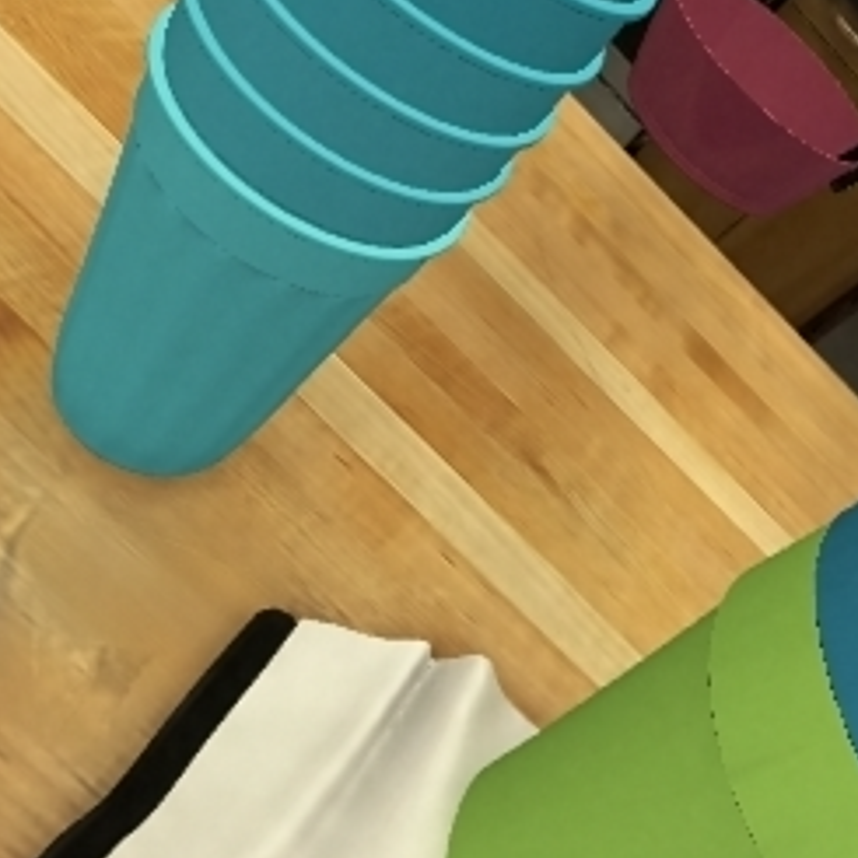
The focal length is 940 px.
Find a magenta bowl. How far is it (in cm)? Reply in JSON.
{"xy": [782, 152], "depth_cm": 38.6}
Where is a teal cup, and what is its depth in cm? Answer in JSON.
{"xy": [439, 78], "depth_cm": 16.1}
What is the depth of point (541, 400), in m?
0.39
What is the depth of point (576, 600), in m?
0.34
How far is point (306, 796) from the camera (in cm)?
23.5
